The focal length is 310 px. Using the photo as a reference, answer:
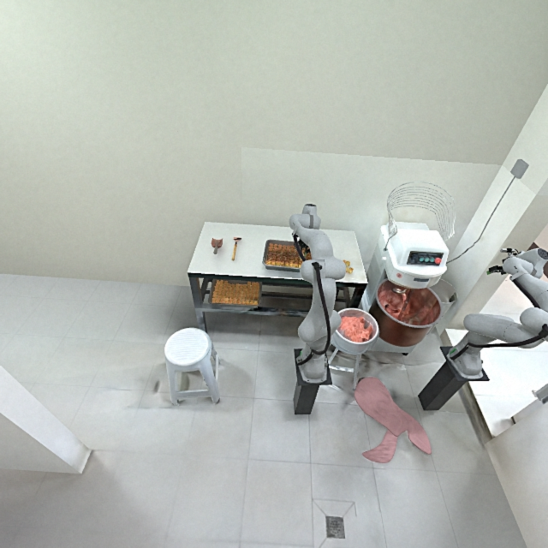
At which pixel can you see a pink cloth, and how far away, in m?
(377, 407), 2.249 m

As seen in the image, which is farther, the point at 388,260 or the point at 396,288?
the point at 396,288

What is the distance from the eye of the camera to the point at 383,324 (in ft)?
7.225

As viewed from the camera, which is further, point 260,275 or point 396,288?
point 396,288

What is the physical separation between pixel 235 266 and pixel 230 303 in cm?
33.7

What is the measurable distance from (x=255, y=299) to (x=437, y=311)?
1.314 metres

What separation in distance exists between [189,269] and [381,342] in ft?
5.207

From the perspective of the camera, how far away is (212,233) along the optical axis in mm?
2354

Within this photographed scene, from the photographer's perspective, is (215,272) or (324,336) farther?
(215,272)

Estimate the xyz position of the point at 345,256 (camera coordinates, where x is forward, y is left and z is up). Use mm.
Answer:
(2234, -516, 127)

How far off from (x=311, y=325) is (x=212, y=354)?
45.03 inches

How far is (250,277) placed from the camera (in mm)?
2048

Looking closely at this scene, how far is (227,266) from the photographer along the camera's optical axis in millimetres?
2090

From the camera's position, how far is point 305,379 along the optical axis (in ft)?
5.818

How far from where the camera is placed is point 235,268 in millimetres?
2082

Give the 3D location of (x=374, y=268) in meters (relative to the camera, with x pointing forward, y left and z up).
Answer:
(2.534, -0.823, 0.046)

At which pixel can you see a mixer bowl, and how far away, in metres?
(412, 336), 2.145 metres

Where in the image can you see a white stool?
(184,354)

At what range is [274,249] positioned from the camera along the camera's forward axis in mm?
2183

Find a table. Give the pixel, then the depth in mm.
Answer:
(253,238), 2333 mm

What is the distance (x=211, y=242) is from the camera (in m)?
2.270
